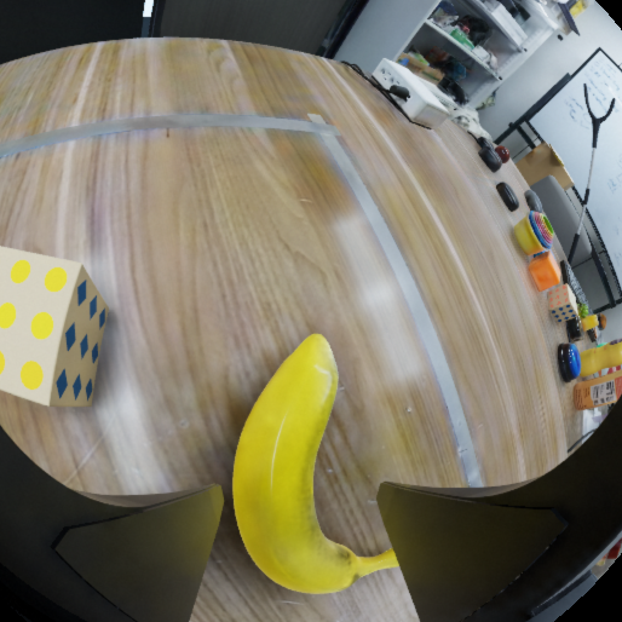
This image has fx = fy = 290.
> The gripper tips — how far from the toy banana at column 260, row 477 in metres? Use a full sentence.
Measured at the fingertips, my distance to the toy banana is 0.020 metres.
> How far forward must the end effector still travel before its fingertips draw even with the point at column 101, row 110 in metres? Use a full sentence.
The axial distance from the jaws to the point at column 101, row 110 is 0.132 metres.
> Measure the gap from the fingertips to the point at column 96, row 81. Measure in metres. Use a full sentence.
The point at column 96, row 81 lies roughly 0.372 metres from the fingertips.
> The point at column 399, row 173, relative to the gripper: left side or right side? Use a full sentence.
From the hand's current position, the point at column 399, row 173 is to the right.
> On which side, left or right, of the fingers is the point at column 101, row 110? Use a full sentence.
In the photo, the point at column 101, row 110 is found to the left of the gripper.
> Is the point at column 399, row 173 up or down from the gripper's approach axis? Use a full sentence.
For pointing at the point at column 399, row 173, the required vertical shift in the tool frame is up.
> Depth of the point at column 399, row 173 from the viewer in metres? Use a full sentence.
Measured from the camera, the point at column 399, row 173 is 0.295 metres away.
